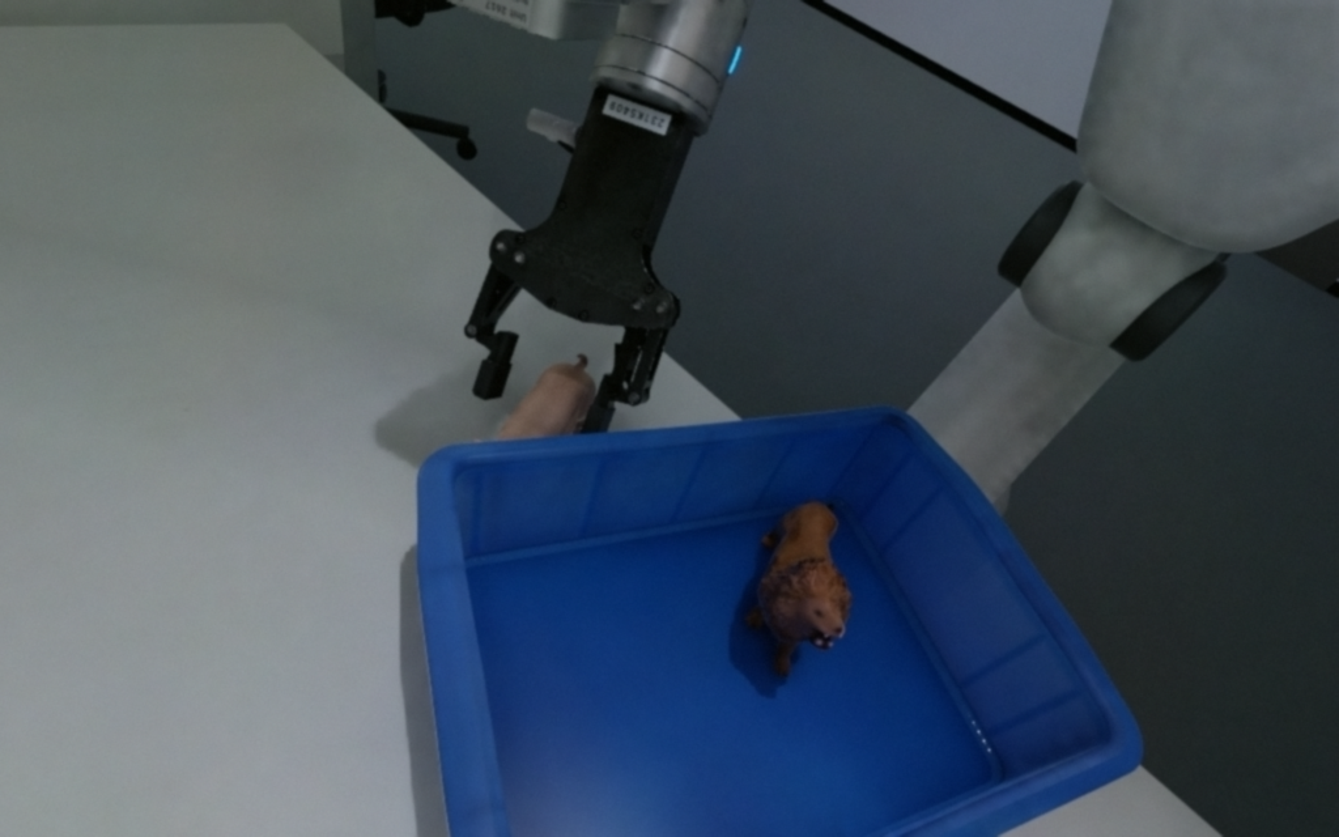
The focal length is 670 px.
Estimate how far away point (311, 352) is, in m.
0.36
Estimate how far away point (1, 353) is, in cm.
31.2
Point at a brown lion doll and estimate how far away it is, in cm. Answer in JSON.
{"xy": [787, 598], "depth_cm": 26.2}
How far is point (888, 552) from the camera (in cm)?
35.5
